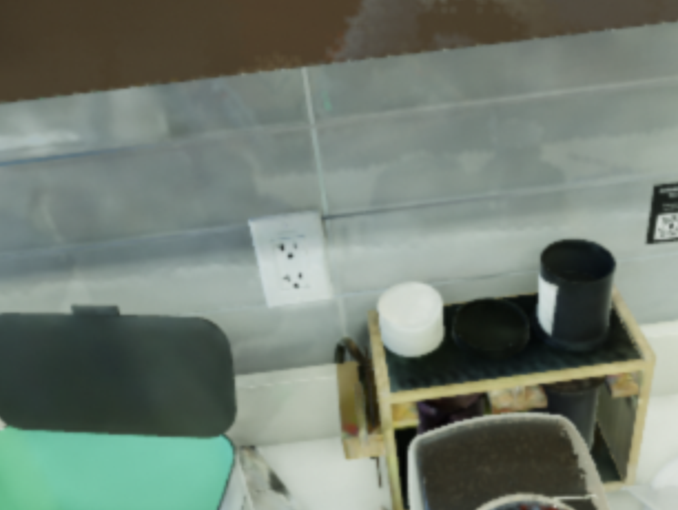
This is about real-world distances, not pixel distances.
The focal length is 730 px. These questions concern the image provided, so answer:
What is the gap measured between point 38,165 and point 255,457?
42.3cm

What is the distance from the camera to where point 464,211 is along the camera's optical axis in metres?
0.74

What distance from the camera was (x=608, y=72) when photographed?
0.65m

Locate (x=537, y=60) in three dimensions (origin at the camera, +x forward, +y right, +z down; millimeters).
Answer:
(640, 180, -176)

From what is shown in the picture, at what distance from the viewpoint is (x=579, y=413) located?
0.74 meters

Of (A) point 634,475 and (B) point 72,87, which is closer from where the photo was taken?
(B) point 72,87

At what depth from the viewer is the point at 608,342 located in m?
0.70

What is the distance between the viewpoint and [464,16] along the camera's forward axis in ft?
0.91

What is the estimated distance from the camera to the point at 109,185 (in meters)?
0.70

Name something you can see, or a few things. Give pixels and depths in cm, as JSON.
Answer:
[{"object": "white round container", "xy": [419, 320], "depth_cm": 70.0}]

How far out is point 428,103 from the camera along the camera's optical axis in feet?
2.17

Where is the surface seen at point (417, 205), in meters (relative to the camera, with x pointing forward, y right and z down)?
(0.728, 0.080, -0.052)

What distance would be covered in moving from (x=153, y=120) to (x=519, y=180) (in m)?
0.36

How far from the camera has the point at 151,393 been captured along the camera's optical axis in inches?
25.64

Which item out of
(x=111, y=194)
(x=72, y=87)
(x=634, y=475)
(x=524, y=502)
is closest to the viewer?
(x=72, y=87)

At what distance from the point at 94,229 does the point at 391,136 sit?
1.010 feet

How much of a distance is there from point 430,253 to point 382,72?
214 millimetres
